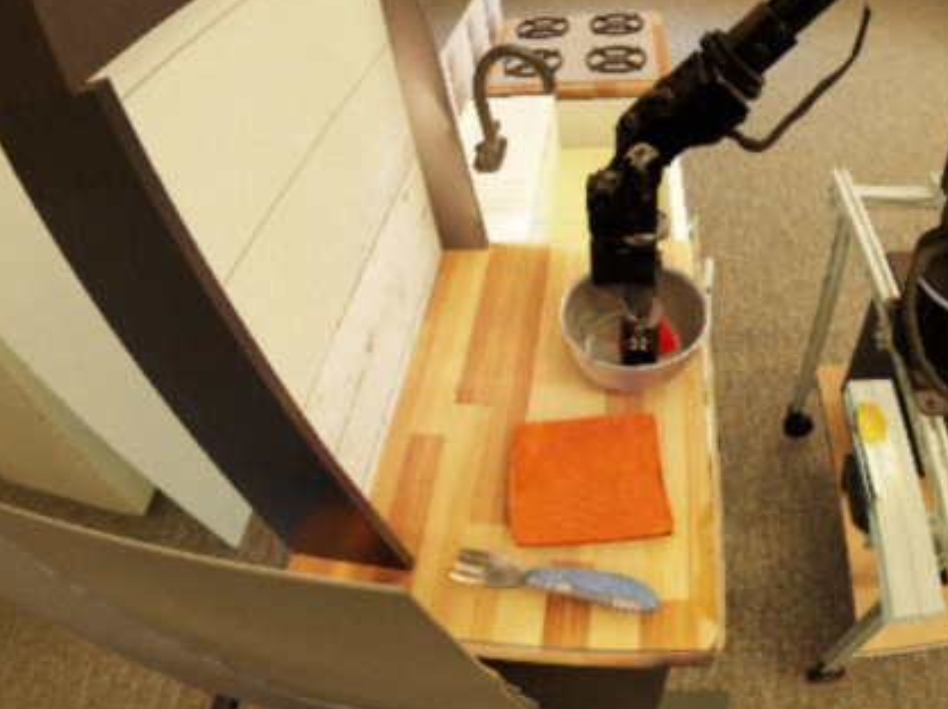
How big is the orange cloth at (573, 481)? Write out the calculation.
Real size: about 10.6 cm
Edges: (507, 488), (661, 474)
Size in pixels = sqrt((661 - 507)^2 + (488 - 474)^2) = 155 px
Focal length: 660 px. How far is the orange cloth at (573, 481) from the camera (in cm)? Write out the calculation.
Depth = focal length * real size / size in pixels = 660 * 10.6 / 155 = 45.1 cm
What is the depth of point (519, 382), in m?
0.52
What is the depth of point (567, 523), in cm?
41.1
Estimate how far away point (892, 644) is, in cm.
59.6
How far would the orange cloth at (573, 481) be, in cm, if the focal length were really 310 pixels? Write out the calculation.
Depth = focal length * real size / size in pixels = 310 * 10.6 / 155 = 21.2 cm
